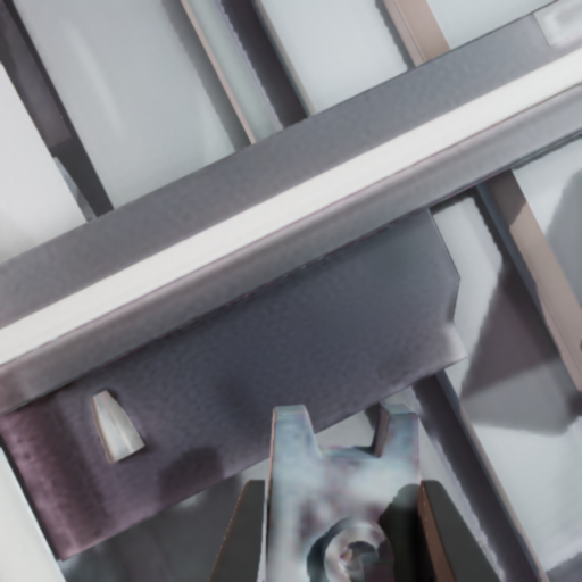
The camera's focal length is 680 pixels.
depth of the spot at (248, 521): 4.2 inches
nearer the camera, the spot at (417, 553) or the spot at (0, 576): the spot at (417, 553)
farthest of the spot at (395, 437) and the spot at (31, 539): the spot at (31, 539)
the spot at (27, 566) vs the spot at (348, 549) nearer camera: the spot at (348, 549)
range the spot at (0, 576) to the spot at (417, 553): 3.4 inches
